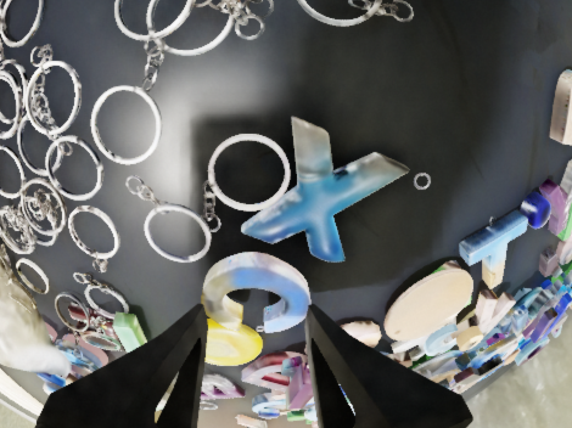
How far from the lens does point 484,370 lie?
14.7 centimetres

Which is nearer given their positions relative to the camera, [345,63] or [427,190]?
[345,63]

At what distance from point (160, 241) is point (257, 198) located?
46mm

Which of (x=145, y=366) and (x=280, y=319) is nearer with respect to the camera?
(x=145, y=366)

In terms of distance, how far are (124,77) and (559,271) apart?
0.297 meters

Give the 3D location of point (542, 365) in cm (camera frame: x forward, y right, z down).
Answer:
(22.5, 38.7, 22.3)

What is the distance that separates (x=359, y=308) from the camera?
0.135 meters

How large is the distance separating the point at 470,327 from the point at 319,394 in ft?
0.403

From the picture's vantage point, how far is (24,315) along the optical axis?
10.3cm

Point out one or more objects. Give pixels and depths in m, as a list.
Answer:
- beige oval disc (447,287): 0.119 m
- silver metal ring (175,52): 0.066 m

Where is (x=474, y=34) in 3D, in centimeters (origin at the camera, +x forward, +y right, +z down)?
(6.7, 7.0, -6.6)

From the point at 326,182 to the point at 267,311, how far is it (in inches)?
2.51

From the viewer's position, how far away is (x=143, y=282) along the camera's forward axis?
116 mm

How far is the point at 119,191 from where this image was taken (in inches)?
3.58

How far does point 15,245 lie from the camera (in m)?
0.091

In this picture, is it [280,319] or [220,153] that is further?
[280,319]

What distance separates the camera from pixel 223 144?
0.271 feet

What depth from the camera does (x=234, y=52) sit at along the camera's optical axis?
0.232 feet
